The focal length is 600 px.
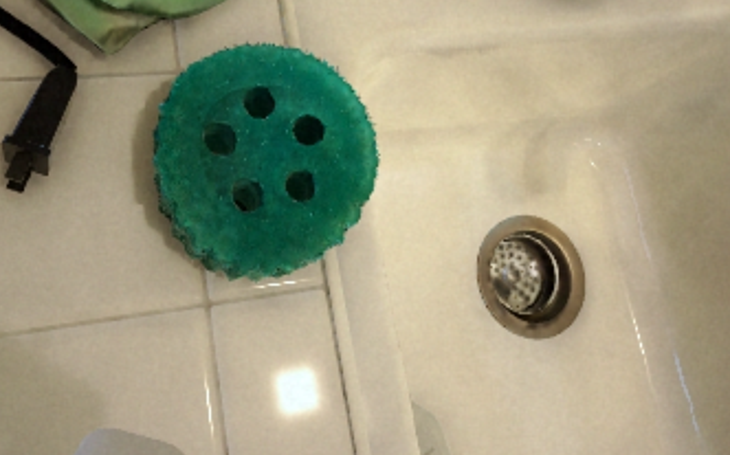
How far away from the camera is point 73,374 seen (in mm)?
240

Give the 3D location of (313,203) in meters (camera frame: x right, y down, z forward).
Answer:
(-0.022, -0.010, 0.244)

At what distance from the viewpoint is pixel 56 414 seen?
0.236 metres

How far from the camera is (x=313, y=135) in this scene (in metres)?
0.262

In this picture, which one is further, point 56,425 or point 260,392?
point 260,392

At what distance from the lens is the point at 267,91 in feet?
0.809

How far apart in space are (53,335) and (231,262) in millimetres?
82

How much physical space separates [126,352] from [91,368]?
0.049 ft

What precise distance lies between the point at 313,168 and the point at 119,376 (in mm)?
119

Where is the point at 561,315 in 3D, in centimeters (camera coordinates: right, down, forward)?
(17.6, 7.8, 57.2)

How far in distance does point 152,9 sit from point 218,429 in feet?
0.613

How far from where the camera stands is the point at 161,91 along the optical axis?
27.1 centimetres

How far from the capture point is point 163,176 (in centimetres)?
22.9

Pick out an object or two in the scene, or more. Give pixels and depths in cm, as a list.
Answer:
- green round scrubber (304,137): 27.2 cm
- black power cord (47,128): 22.8 cm

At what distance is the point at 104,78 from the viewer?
26.3cm

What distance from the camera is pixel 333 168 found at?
24.8 centimetres

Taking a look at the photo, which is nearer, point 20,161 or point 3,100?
point 20,161
